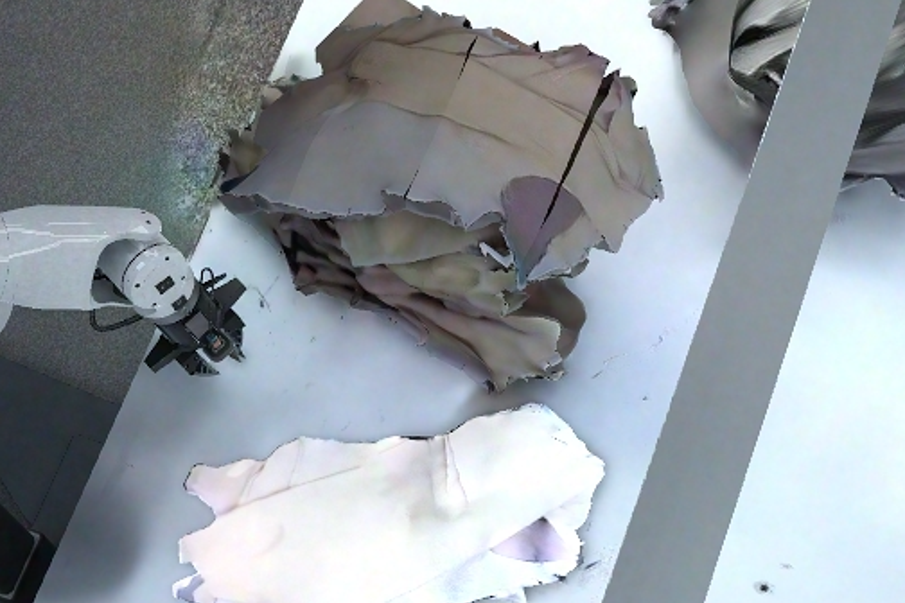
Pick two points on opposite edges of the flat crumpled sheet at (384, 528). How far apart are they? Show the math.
Real span: about 57.6 cm
Edge pixels: (188, 576), (603, 475)
Apparent span = sqrt((603 - 188)^2 + (576 - 475)^2) = 427 px
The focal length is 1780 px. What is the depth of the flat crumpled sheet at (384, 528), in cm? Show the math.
Distance = focal length * real span / apparent span = 1780 * 57.6 / 427 = 240.1 cm
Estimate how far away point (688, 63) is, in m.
2.600
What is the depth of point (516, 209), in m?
2.178
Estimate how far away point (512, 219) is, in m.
2.176
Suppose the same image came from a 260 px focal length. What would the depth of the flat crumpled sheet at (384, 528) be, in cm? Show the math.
Distance = focal length * real span / apparent span = 260 * 57.6 / 427 = 35.1 cm
